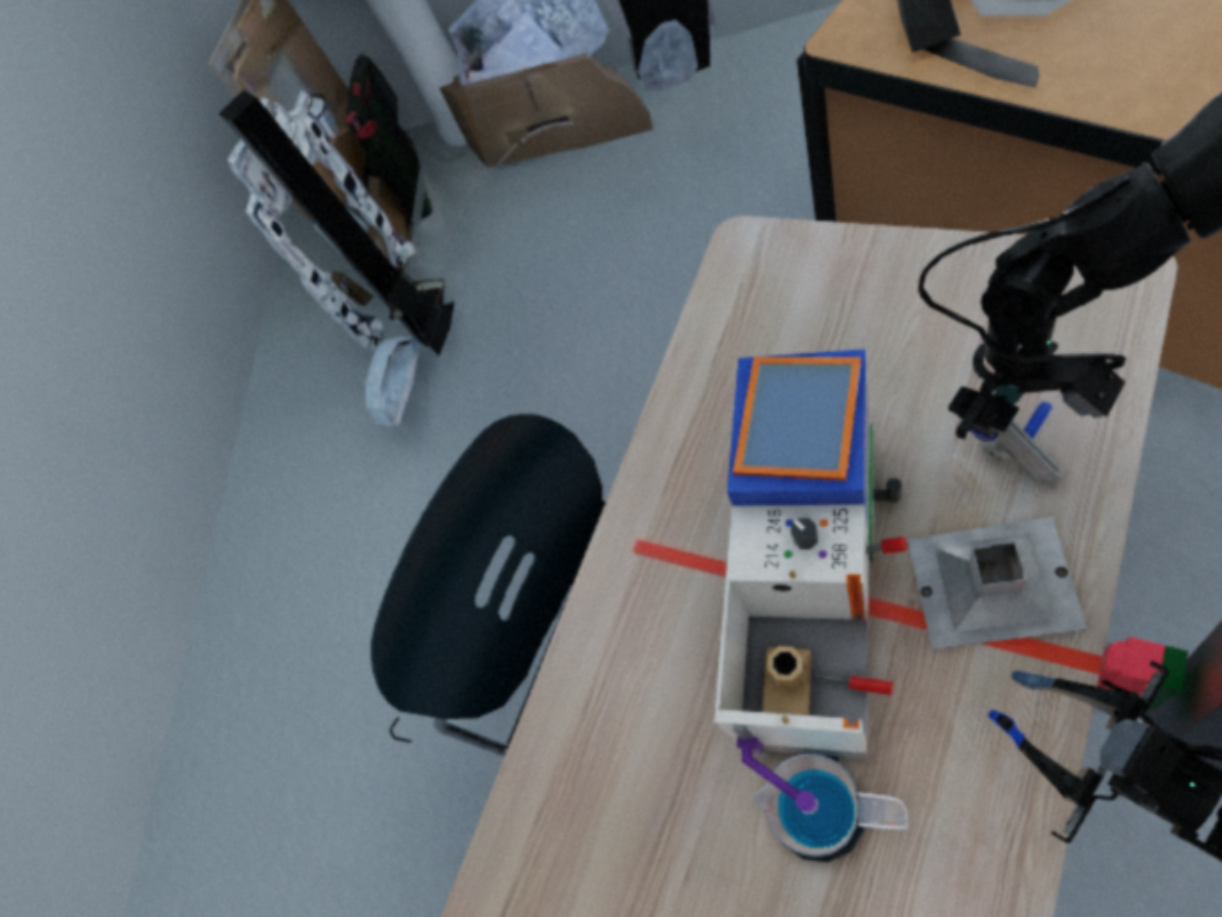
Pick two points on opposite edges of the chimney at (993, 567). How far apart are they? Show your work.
Actual span ≈ 13.3 cm
Edges: (987, 526), (1005, 639)
Apparent span = sqrt((1005 - 987)^2 + (639 - 526)^2) = 114 px
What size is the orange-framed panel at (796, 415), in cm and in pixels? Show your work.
Actual span ≈ 11.1 cm
Edges: (745, 409), (852, 422)
Apparent span = sqrt((852 - 745)^2 + (422 - 409)^2) = 108 px
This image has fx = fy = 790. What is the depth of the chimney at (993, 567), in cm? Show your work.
Distance from the camera = focal length * actual span / apparent span = 790 * 13.3 / 114 = 92.2 cm
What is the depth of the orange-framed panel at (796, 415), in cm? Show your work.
Distance from the camera = focal length * actual span / apparent span = 790 * 11.1 / 108 = 81.2 cm
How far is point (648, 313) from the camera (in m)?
2.141
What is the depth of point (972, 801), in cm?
80.9
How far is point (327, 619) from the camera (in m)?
2.050
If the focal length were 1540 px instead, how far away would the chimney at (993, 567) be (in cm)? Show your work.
Distance from the camera = focal length * actual span / apparent span = 1540 * 13.3 / 114 = 179.7 cm
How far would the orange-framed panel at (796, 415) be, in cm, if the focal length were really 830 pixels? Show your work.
Distance from the camera = focal length * actual span / apparent span = 830 * 11.1 / 108 = 85.3 cm
